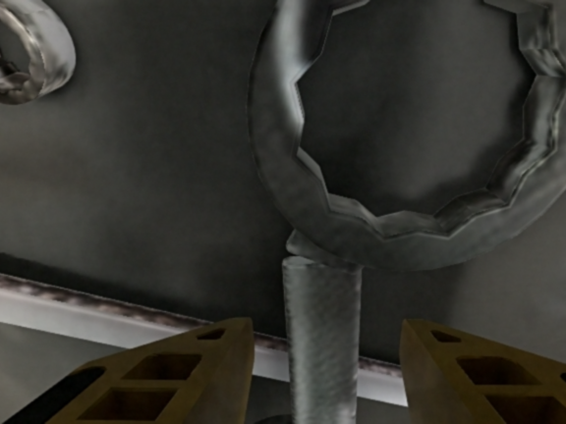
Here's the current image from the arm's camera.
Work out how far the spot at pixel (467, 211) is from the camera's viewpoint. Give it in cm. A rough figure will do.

8 cm

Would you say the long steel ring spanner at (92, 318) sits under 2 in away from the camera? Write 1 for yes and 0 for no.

0

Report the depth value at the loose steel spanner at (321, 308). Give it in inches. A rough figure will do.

4 in

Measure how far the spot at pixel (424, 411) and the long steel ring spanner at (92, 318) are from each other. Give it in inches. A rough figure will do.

4 in

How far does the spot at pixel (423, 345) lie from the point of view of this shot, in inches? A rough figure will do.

3 in

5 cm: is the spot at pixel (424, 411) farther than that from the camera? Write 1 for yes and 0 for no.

1

